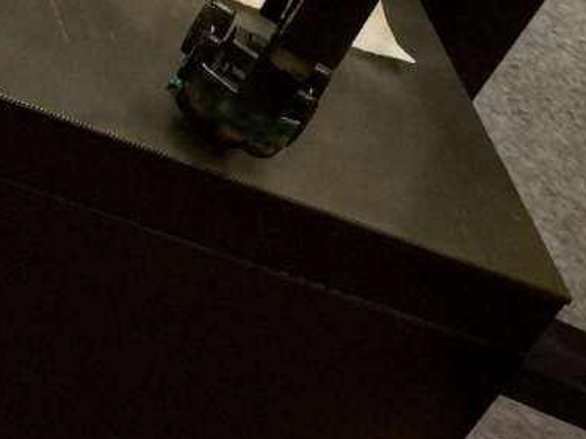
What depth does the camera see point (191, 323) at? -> I'd estimate 1.68 meters.
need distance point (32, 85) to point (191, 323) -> Around 0.15 meters, point to point.
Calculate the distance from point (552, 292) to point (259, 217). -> Roughly 0.16 meters in a straight line.
